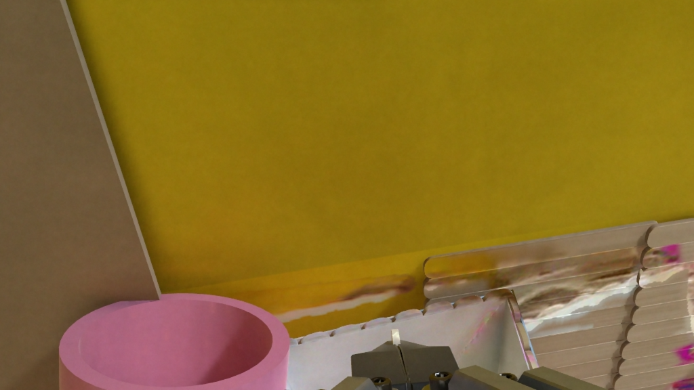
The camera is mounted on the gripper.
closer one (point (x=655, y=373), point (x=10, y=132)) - point (x=10, y=132)
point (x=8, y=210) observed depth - 203 millimeters
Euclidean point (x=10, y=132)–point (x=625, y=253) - 217 millimeters
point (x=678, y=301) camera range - 304 millimeters
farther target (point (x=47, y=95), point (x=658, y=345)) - point (x=658, y=345)
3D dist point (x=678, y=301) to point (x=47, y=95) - 249 millimeters
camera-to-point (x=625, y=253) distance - 287 millimeters
